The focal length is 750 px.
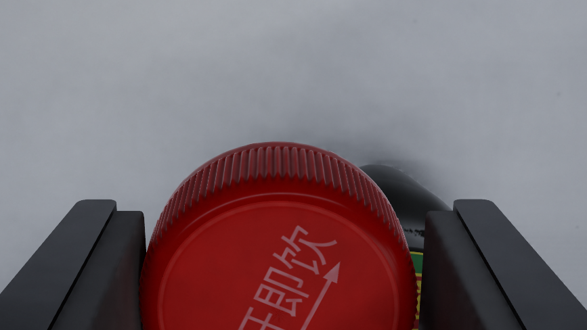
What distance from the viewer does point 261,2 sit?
0.203 meters

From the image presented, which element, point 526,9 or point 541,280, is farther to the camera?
point 526,9

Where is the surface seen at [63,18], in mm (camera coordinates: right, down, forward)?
(-63, -40, 203)

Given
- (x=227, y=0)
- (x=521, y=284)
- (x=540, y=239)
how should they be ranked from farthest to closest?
(x=540, y=239) → (x=227, y=0) → (x=521, y=284)

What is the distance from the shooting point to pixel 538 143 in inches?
8.58

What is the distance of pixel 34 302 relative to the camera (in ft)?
0.201

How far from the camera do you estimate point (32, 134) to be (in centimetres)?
21.4

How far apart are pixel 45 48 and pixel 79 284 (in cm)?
15.5

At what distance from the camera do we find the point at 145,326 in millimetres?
79

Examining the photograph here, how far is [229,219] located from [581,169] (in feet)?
0.566

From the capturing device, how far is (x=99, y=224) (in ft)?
0.250

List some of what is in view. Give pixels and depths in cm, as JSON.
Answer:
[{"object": "red plastic bottle cap", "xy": [267, 262], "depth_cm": 7.6}]

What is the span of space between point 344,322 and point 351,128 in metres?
0.140

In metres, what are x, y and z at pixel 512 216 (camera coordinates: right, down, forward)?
(0.065, 0.015, 0.226)

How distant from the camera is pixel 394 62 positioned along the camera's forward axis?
0.686 feet

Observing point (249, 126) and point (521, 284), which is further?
point (249, 126)

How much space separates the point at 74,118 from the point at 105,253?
150mm

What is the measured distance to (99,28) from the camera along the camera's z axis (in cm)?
20.4
